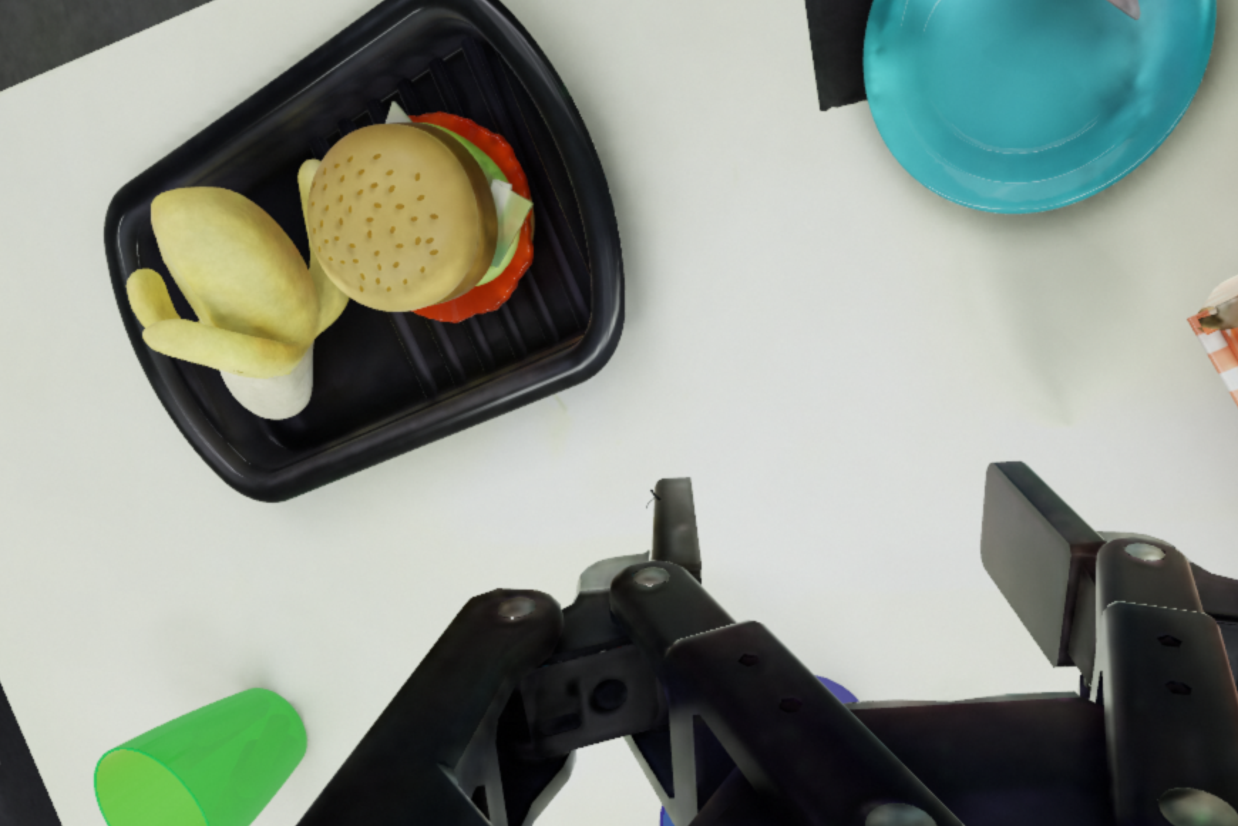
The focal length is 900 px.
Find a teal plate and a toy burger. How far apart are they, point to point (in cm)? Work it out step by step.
Teal plate: at (1011, 79), depth ≈ 28.4 cm
Toy burger: at (446, 232), depth ≈ 31.0 cm
Offset in the image plane ≈ 18.9 cm
Depth offset = 31.0 - 28.4 = 2.6 cm
Total distance = √(offset in the image plane² + depth offset²) = √(18.9² + 2.6²) = 19.1 cm
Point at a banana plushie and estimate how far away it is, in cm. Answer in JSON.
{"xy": [224, 261], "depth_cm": 32.9}
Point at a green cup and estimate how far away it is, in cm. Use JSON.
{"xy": [170, 795], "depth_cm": 48.8}
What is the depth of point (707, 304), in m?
0.346
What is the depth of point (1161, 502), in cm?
30.8
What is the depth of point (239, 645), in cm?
50.8
